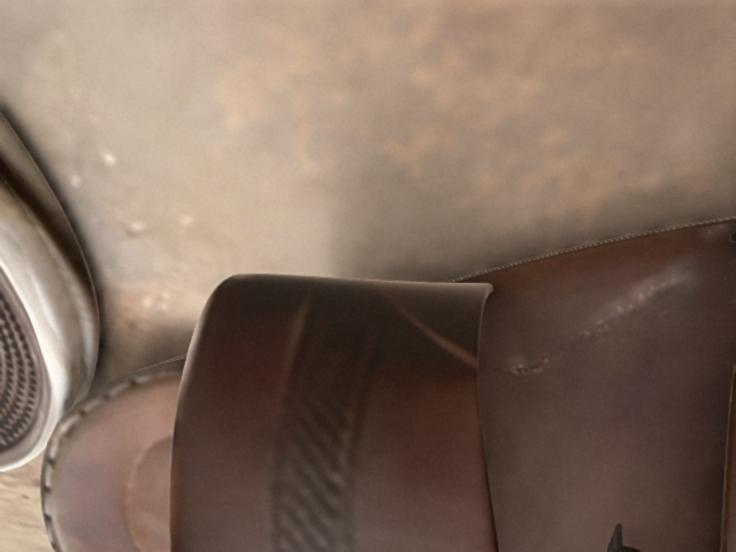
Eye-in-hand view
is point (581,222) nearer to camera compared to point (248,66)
No.
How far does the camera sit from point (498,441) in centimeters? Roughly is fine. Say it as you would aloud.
Fifteen centimetres.
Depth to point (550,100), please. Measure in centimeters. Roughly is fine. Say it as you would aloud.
Thirteen centimetres.
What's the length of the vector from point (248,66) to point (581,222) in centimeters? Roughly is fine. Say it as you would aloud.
Nine centimetres.
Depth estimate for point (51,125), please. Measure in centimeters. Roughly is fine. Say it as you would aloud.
Fifteen centimetres.
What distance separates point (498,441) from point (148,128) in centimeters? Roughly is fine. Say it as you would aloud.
Twelve centimetres.
